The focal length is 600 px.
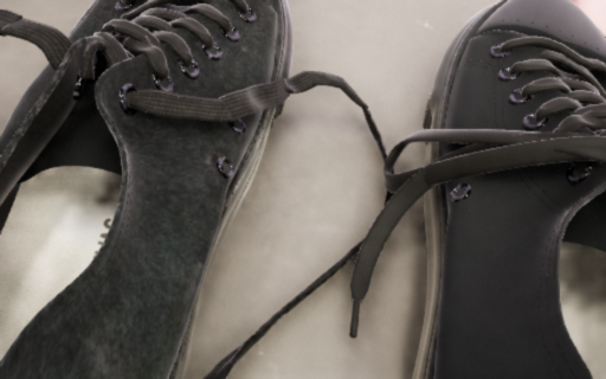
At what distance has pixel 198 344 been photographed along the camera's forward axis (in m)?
0.189

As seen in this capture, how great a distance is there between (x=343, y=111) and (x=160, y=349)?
15.9 cm

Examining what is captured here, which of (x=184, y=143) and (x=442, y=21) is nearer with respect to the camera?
(x=184, y=143)

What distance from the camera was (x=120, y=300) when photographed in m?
0.129

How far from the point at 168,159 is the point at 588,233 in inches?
4.73

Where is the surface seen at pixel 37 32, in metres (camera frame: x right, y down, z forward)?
(-0.075, -0.044, 0.169)

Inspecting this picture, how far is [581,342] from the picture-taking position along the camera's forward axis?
186 millimetres

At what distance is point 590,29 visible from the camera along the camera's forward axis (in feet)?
0.846

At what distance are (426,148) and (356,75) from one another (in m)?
0.056

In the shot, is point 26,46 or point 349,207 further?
point 26,46

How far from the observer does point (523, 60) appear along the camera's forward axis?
228 millimetres

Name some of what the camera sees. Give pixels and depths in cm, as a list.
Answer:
- lace (162, 104): 17.1 cm

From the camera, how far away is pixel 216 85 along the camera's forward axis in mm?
201

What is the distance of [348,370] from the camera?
190mm

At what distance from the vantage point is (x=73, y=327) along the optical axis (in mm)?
114

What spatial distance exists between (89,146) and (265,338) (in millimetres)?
81

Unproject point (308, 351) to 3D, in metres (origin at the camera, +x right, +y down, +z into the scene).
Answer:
(0.002, 0.052, 0.192)

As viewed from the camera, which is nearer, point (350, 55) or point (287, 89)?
point (287, 89)
